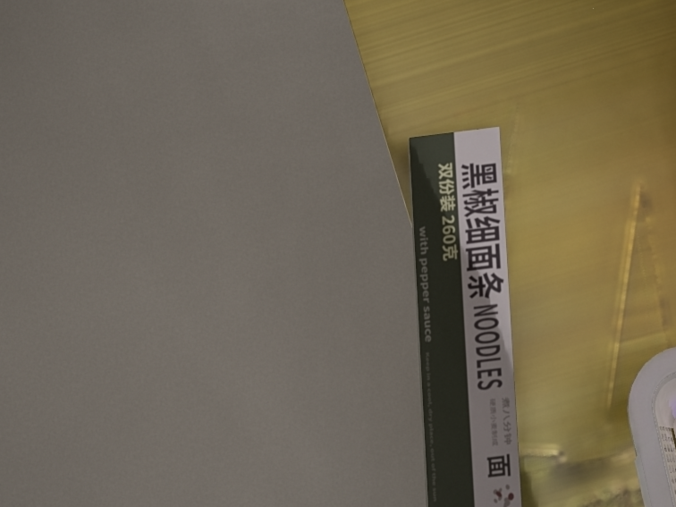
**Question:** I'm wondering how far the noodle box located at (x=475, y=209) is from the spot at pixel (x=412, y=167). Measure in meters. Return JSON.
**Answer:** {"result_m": 0.05}

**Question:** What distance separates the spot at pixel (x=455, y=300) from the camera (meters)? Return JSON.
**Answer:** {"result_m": 1.22}

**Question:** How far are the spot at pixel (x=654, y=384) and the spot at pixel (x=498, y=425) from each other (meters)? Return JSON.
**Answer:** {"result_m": 0.12}

